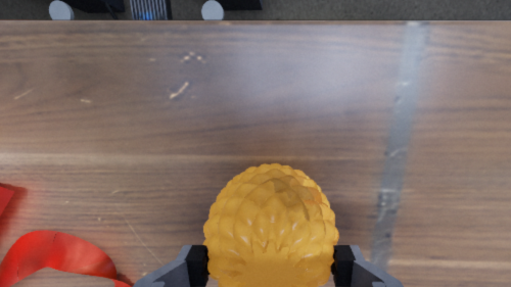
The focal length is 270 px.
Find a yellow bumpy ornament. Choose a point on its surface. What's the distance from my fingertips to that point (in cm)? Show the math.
Where the fingertips would meet: pixel (271, 254), depth ≈ 16.1 cm
Yellow bumpy ornament: pixel (257, 242), depth ≈ 13.4 cm
Ahead = object depth − fingertip depth = 13.4 − 16.1 = -2.7 cm
Right of the fingertips ≈ -0.6 cm
Down from the fingertips ≈ -1.2 cm
Distance = √(ahead² + right² + down²) = √((-2.7)² + (-0.6)² + (-1.2)²) = 3.0 cm
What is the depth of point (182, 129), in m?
0.239
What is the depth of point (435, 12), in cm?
95.2
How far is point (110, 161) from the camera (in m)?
0.250
